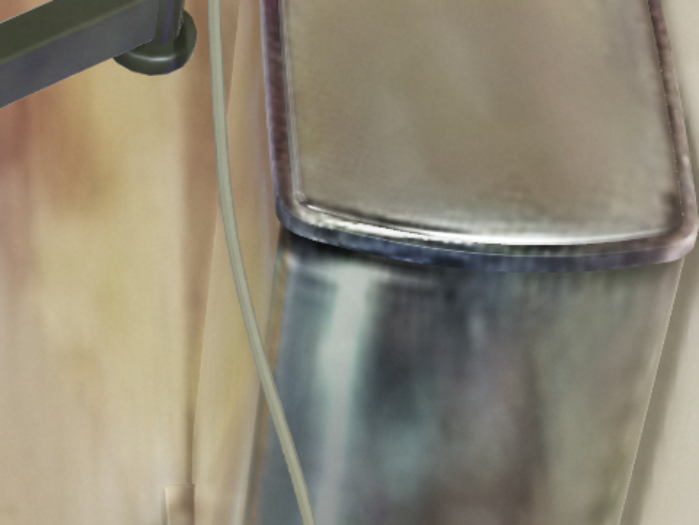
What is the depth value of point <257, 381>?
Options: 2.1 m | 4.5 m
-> 2.1 m
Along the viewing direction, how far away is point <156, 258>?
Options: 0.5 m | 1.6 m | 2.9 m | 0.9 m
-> 2.9 m
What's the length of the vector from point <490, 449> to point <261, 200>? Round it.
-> 0.2 m
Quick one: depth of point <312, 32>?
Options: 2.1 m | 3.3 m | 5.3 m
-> 2.1 m
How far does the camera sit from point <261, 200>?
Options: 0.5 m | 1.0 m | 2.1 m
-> 2.1 m
